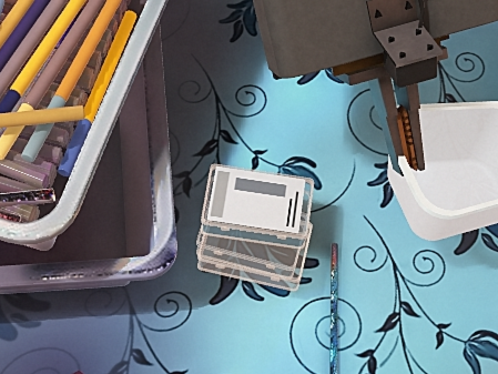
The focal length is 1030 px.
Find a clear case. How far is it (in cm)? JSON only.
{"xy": [222, 256], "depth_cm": 65.4}
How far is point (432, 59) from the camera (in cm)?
55.6
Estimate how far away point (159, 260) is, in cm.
61.3
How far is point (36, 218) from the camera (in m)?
0.603
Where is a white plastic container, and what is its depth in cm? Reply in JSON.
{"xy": [489, 137], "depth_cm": 67.8}
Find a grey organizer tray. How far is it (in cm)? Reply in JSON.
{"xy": [102, 123], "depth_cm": 56.9}
